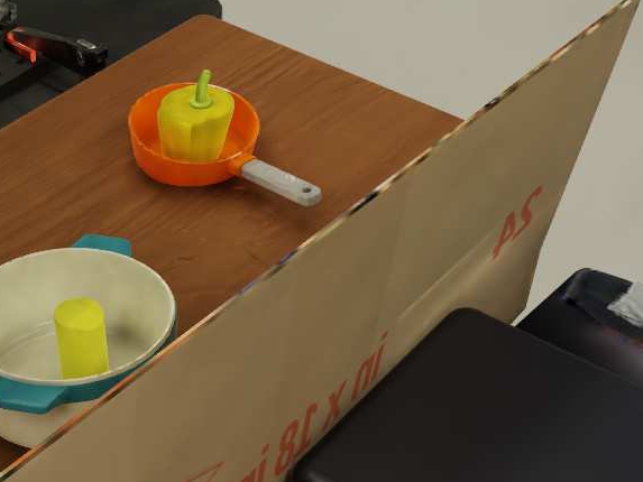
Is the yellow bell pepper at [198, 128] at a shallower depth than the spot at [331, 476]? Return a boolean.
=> false
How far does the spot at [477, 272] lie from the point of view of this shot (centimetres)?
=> approx. 119.3 centimeters
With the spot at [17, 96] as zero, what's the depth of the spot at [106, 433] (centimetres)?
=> approx. -57.1 centimeters
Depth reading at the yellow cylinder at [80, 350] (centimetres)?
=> approx. 104.3 centimeters
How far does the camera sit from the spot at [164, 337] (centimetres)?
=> approx. 103.2 centimeters
